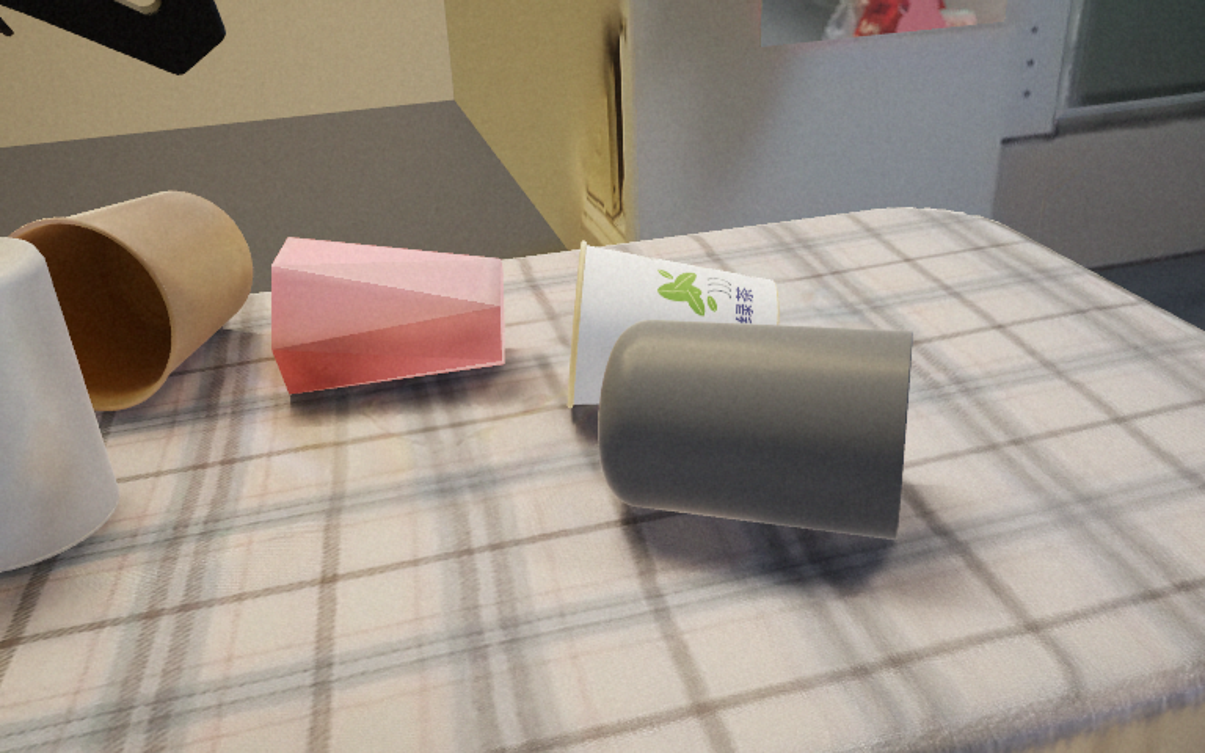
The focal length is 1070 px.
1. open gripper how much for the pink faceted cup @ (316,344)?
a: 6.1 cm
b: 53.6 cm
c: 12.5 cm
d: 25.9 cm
a
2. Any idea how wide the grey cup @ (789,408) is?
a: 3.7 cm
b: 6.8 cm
b
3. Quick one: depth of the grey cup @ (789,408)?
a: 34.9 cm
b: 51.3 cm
a
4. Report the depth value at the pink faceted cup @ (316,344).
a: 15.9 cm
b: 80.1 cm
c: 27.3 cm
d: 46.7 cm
d
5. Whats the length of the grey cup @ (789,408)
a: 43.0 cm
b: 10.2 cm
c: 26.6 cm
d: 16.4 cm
b
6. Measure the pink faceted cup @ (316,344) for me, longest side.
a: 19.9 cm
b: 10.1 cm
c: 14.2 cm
b
